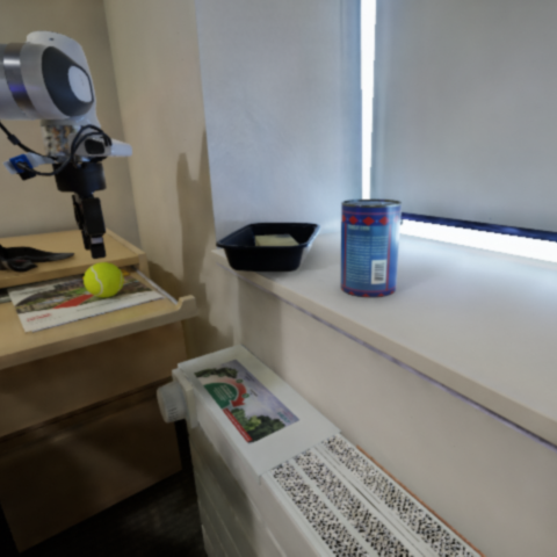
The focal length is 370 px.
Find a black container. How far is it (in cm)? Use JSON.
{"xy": [294, 255], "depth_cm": 55.5}
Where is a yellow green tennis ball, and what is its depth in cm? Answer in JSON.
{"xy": [103, 282], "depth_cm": 67.6}
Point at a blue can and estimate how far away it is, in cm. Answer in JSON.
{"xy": [360, 218], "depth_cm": 43.2}
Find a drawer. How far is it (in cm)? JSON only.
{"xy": [125, 440], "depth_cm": 95.4}
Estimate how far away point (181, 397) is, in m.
0.592
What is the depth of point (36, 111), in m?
0.511
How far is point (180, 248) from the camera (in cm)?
94.8
